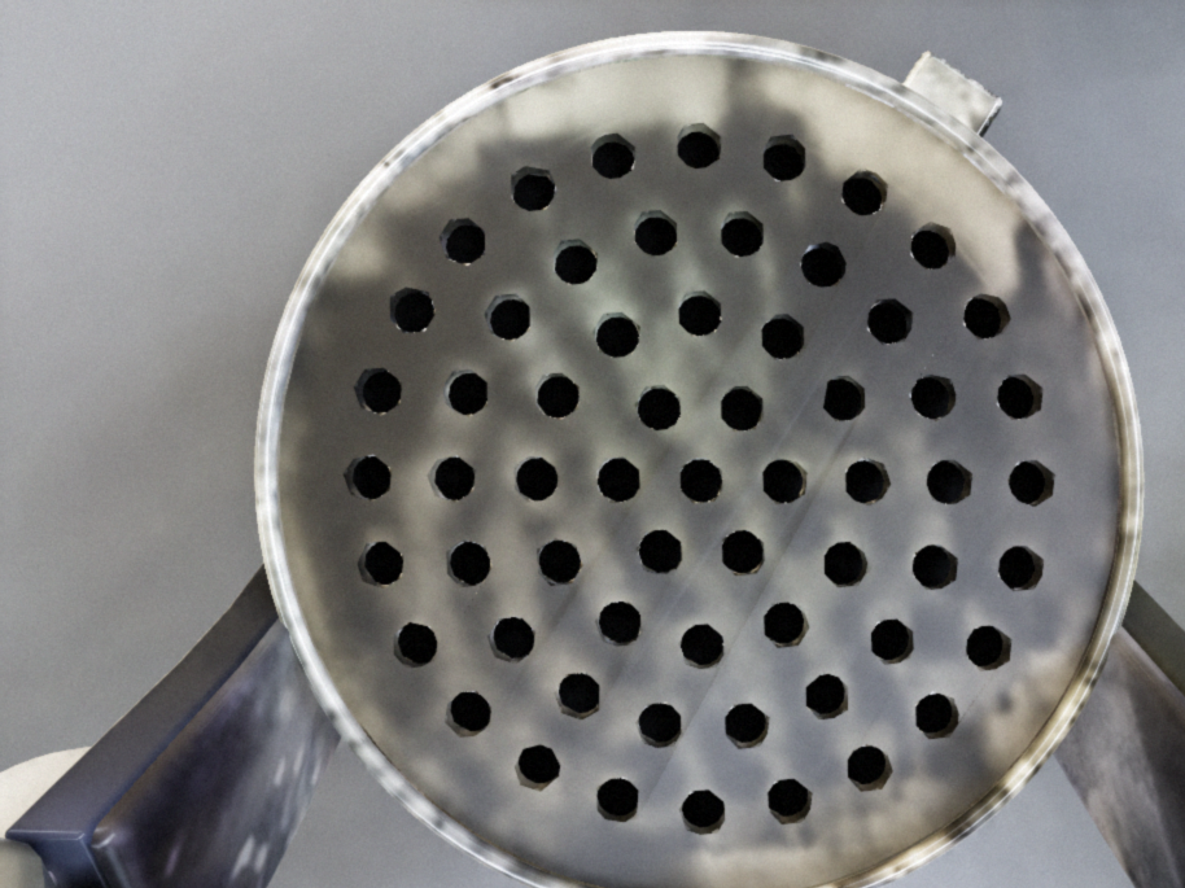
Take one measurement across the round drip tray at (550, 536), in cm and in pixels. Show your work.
True size ~ 9.2 cm
Edge pixels: (254, 477), (1143, 477)
Size in pixels = 1143 - 254 = 889 px
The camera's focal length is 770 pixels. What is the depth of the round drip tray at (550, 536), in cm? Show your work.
Distance = focal length * true size / size in pixels = 770 * 9.2 / 889 = 8.0 cm
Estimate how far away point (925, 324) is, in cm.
8.0
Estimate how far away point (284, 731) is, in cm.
7.7
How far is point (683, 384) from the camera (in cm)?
8.0
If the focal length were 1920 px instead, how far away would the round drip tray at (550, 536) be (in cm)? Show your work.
Distance = focal length * true size / size in pixels = 1920 * 9.2 / 889 = 19.9 cm
